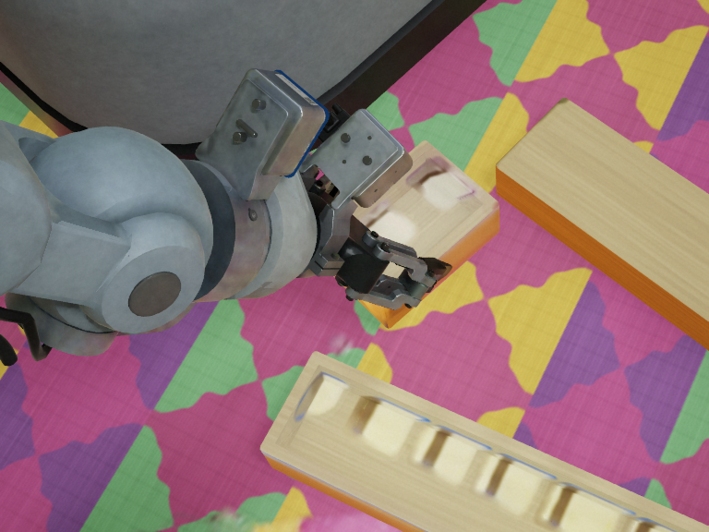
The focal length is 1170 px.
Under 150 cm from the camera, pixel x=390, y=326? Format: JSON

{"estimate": true}

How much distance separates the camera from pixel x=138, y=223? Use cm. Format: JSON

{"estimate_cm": 52.3}

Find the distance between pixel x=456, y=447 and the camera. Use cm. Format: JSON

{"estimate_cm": 77.3}

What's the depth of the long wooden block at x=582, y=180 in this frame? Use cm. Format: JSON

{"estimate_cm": 81.3}

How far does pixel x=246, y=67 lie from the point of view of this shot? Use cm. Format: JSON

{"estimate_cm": 72.9}

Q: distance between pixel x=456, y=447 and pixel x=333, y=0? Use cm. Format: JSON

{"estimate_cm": 30.0}

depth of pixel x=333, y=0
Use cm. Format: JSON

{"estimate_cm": 73.0}

